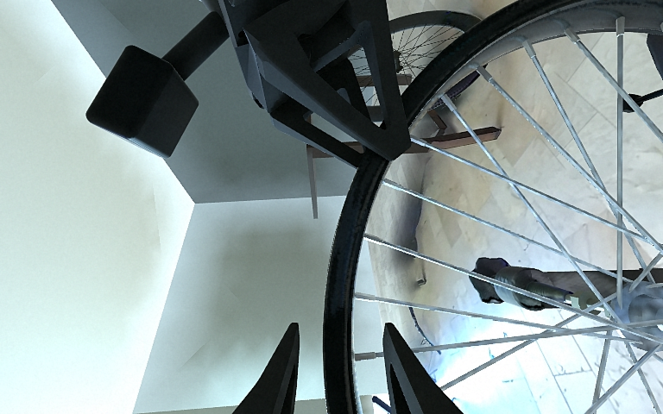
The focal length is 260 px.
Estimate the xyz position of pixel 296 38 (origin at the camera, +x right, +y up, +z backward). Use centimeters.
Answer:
(-1.5, 7.1, -11.2)

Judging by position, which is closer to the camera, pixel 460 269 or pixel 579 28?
pixel 460 269

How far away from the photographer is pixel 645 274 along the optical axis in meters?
0.173

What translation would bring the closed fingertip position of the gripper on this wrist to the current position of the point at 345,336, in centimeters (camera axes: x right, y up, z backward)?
(0.2, -0.7, -0.9)

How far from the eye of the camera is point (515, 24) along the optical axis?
15.2cm

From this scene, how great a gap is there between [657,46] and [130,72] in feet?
1.315

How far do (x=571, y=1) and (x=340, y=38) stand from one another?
0.146 meters

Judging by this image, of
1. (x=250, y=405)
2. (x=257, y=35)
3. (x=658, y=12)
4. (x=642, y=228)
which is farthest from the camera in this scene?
(x=658, y=12)

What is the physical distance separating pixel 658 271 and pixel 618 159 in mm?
188

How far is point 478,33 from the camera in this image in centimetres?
14.9

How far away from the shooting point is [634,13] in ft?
0.562

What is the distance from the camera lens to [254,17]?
0.127 m

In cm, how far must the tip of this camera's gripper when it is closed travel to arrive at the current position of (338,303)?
1.3

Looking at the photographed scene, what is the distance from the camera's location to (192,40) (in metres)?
0.140

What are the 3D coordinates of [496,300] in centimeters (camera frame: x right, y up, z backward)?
(21.0, -11.9, -33.6)

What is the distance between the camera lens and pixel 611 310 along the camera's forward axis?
6.67 inches

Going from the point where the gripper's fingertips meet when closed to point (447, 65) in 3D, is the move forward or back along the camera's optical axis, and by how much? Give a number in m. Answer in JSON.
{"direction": "forward", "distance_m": 0.029}

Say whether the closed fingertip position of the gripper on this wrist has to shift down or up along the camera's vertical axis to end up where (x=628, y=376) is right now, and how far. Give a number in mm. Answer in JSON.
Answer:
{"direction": "down", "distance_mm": 48}

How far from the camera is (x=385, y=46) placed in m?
0.126

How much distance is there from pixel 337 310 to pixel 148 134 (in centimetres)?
12.6

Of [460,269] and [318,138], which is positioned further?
[318,138]

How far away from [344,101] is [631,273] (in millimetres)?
356

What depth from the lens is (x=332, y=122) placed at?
0.432ft

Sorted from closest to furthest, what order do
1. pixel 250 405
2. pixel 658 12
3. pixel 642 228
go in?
pixel 250 405, pixel 642 228, pixel 658 12

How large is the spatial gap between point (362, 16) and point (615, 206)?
160 mm

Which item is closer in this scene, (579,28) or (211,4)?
(211,4)

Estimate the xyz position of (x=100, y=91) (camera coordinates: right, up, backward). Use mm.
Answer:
(-104, 52, -119)
